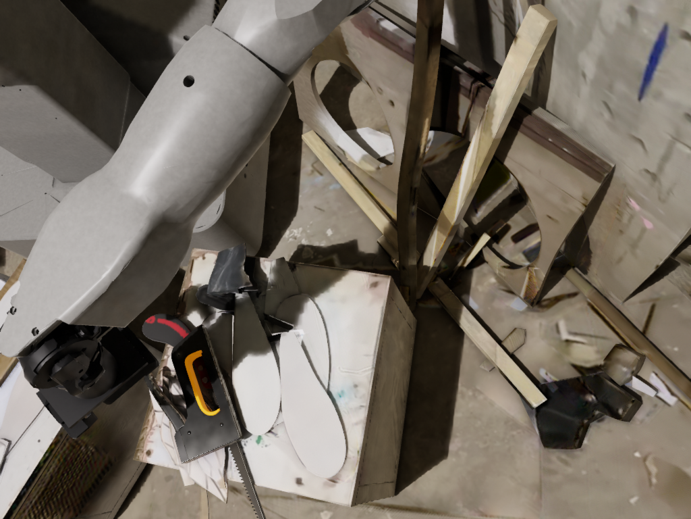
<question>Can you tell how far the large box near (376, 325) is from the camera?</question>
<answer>The camera is 0.868 m from the large box near (376, 325).</answer>
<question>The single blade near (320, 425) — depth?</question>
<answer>I'd say 0.837 m.</answer>
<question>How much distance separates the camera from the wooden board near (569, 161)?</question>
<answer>Depth: 0.822 m.</answer>
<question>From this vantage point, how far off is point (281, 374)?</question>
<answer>Looks like 0.864 m.</answer>
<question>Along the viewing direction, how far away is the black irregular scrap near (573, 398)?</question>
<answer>The black irregular scrap near (573, 398) sits about 1.047 m away.</answer>
